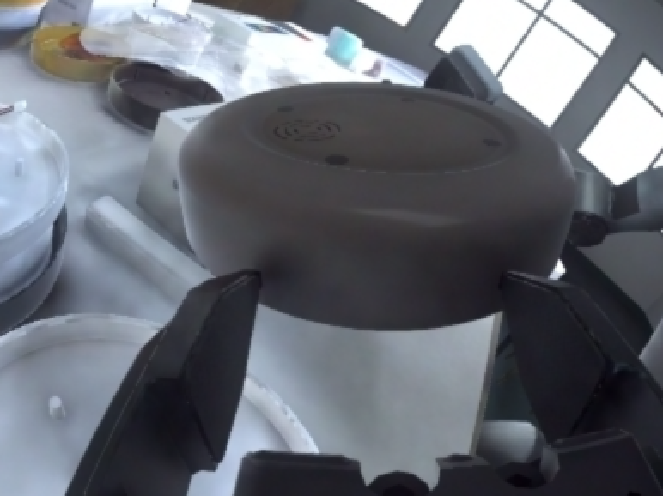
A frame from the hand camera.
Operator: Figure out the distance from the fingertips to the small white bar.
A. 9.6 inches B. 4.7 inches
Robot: A
